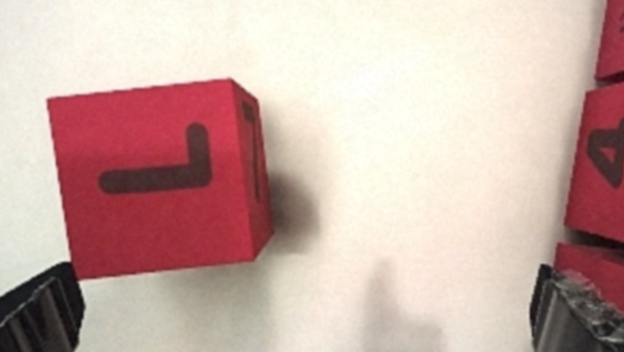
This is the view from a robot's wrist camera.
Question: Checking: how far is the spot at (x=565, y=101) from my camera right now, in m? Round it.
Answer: That's 0.18 m.

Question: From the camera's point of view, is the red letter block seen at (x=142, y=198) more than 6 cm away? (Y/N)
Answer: Y

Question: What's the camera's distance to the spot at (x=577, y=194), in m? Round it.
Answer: Roughly 0.18 m.

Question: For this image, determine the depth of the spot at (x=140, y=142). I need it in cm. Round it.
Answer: Roughly 14 cm.

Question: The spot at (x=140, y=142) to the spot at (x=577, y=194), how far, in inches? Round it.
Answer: ~6 in

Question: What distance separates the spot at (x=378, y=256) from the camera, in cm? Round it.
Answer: 19 cm or so.

